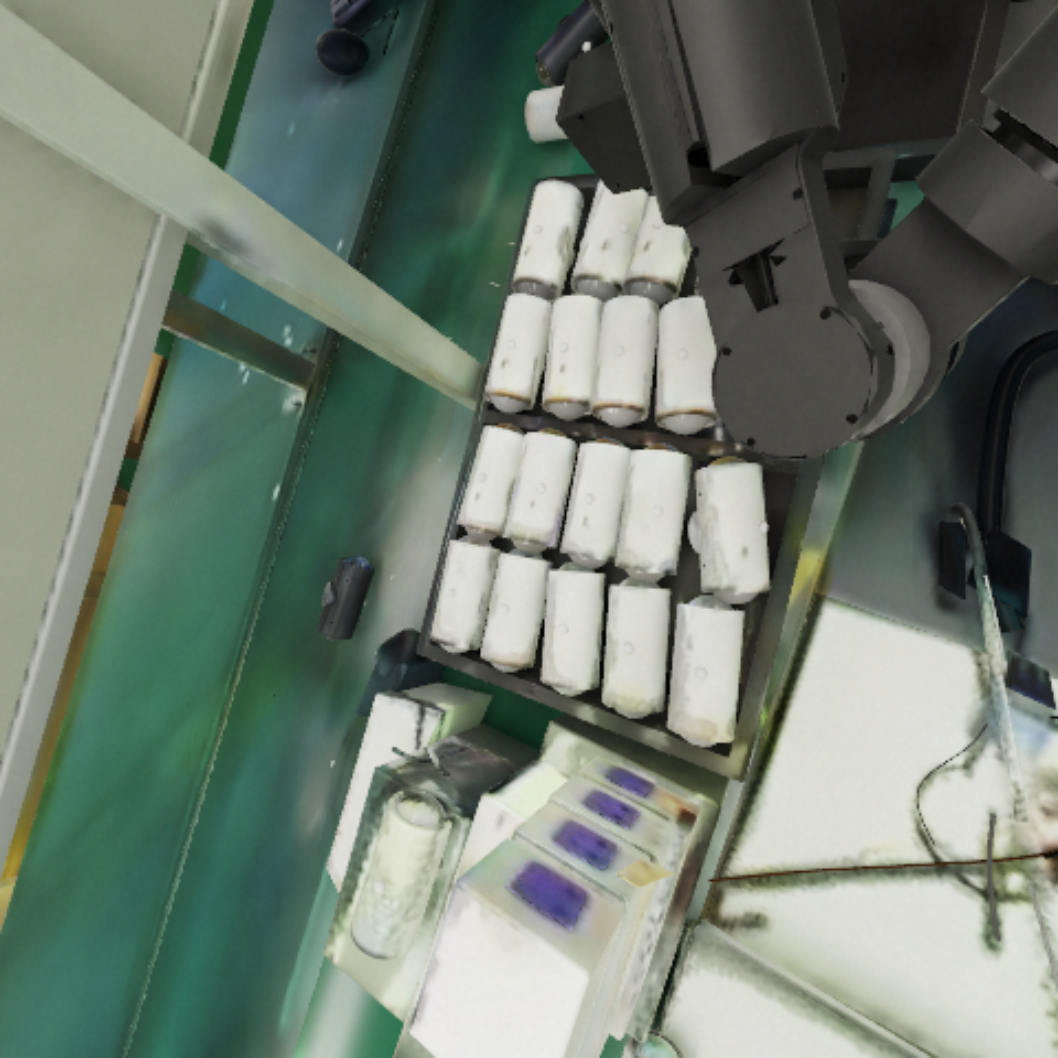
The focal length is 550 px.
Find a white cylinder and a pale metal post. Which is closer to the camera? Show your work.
White cylinder: pixel (503, 382), depth ≈ 54.8 cm
Pale metal post: pixel (252, 236), depth ≈ 35.2 cm
Compare the depths: 35.2 < 54.8
Answer: pale metal post
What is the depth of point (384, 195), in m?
0.842
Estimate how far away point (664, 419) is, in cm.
49.1
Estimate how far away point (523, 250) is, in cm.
55.9
